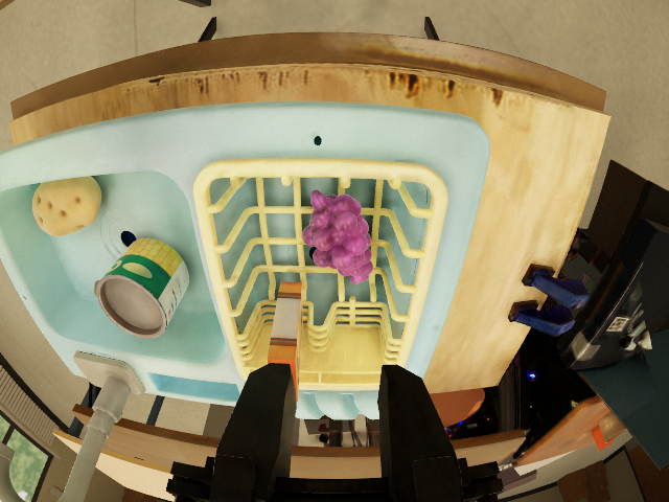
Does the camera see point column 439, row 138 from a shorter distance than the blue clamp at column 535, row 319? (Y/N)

Y.

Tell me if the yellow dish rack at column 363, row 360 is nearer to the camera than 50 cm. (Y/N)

Y.

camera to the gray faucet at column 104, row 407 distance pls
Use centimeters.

21.6 cm.

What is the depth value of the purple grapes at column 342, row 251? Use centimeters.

18.6 cm.

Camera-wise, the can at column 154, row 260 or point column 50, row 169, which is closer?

Point column 50, row 169.

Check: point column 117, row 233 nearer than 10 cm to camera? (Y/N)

N.

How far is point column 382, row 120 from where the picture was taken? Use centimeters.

13.7 cm.

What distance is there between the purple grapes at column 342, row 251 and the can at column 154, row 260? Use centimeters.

14.7 cm.

